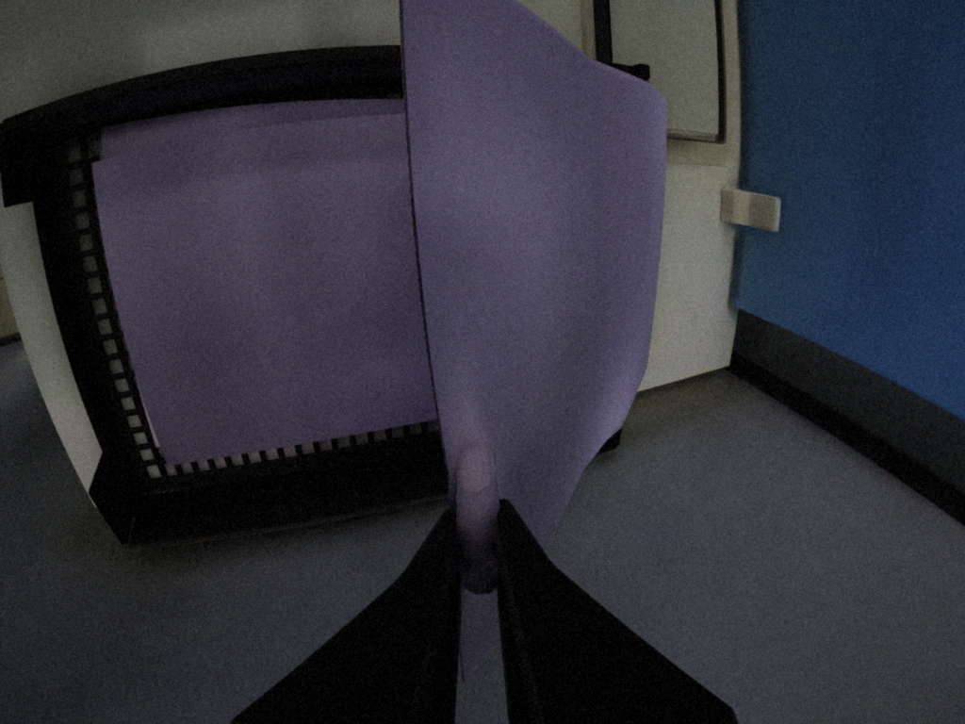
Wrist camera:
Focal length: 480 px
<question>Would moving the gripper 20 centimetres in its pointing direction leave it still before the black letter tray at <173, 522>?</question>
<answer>no</answer>
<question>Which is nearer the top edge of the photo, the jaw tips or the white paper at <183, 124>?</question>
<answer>the white paper at <183, 124></answer>
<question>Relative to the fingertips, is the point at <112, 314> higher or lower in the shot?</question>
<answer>higher</answer>
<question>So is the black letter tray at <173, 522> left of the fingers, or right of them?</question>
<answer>left</answer>
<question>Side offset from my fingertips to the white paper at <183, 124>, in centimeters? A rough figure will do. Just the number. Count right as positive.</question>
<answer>-17</answer>
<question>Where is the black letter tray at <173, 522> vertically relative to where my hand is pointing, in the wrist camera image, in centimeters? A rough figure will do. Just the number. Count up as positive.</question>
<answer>-14</answer>
